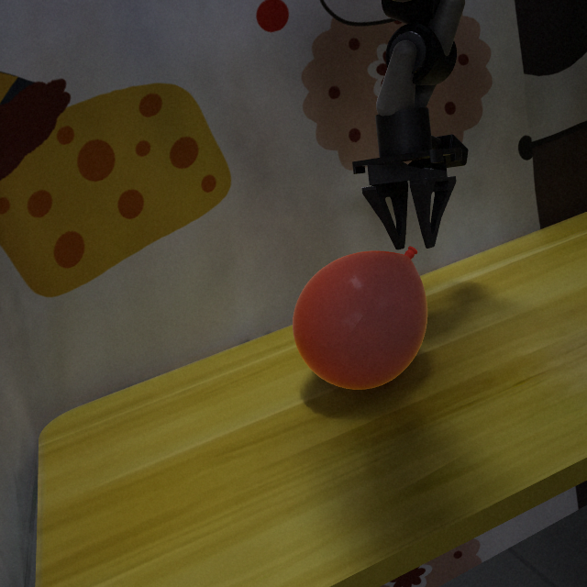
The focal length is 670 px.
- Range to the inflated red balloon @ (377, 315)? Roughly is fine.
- About 62 centimeters.
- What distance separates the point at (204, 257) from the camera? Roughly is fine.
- About 82 centimeters.
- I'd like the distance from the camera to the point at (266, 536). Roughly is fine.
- About 52 centimeters.
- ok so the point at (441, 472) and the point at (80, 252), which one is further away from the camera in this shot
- The point at (80, 252).
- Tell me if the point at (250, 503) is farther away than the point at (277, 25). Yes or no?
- No.
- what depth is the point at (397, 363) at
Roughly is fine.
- About 65 centimeters.
